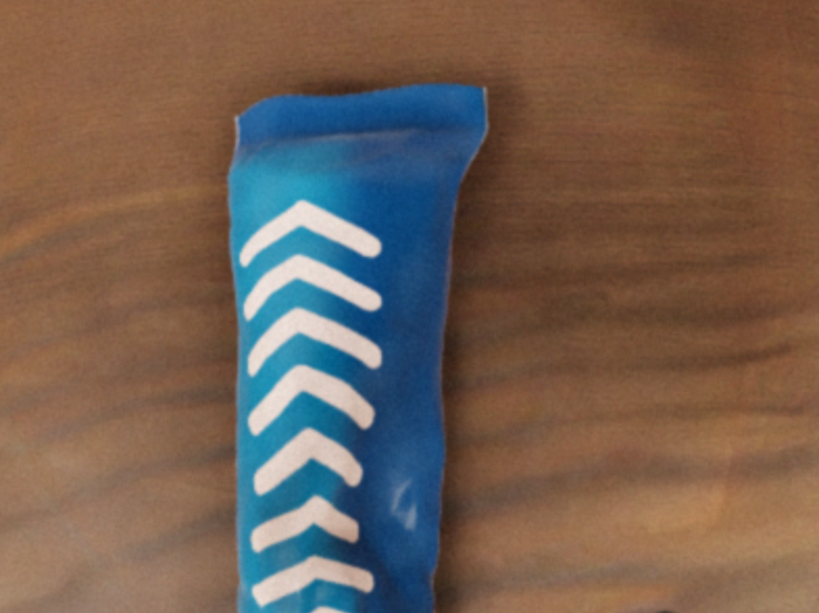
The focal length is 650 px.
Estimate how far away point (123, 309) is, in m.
0.155
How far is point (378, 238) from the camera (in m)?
0.112
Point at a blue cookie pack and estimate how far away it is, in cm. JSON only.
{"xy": [313, 445], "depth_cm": 10.8}
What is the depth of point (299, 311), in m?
0.113
